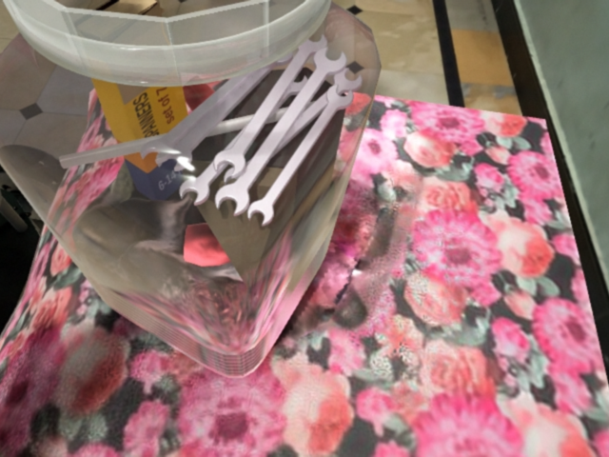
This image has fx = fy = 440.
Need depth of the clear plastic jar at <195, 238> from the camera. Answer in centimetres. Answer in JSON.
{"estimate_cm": 14.4}
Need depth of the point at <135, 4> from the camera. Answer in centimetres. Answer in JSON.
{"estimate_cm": 18.5}
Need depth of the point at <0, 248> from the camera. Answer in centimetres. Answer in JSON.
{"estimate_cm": 81.7}
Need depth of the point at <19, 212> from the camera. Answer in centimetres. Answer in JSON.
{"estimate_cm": 86.2}
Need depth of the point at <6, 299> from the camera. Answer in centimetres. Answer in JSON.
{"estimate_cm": 76.7}
